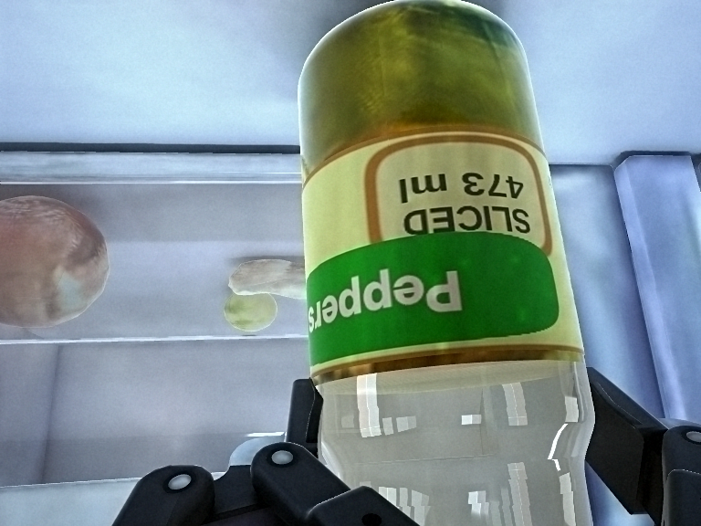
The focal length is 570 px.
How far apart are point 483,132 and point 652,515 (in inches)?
3.68

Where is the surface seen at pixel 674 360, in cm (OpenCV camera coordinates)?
(13.6, 4.1, 24.1)

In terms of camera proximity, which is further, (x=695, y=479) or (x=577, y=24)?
(x=577, y=24)

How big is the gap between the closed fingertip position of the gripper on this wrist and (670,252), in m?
0.15

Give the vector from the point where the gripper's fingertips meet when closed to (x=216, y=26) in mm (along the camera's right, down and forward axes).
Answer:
(-69, -116, 18)

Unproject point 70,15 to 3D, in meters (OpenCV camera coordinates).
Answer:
(-0.087, -0.077, 0.179)

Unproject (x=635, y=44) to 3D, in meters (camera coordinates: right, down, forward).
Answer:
(0.101, -0.077, 0.202)

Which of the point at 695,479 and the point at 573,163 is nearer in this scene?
the point at 695,479

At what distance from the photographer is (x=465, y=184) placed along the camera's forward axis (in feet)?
0.44

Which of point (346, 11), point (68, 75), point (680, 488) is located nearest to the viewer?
point (680, 488)

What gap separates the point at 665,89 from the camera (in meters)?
0.23

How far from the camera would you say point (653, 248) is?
257 mm

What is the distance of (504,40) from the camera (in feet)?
0.51

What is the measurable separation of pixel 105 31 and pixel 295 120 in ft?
0.26

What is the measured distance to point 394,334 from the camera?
4.97 inches

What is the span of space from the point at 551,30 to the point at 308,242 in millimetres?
115

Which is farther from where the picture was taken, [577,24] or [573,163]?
[573,163]

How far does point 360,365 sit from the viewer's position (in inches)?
5.11

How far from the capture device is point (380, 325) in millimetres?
129

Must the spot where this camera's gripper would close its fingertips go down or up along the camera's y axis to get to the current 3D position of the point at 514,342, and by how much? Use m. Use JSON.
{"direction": "up", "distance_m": 0.022}

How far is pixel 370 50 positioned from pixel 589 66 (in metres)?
0.11

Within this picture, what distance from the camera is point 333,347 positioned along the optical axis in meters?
0.14

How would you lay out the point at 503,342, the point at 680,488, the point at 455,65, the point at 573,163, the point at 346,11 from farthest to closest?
the point at 573,163
the point at 346,11
the point at 455,65
the point at 503,342
the point at 680,488

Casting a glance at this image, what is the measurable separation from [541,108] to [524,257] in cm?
12.9

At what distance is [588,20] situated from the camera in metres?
0.19

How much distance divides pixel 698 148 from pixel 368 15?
205 mm

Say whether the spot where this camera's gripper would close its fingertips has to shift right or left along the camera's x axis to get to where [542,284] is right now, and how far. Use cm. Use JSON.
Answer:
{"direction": "right", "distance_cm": 1.9}
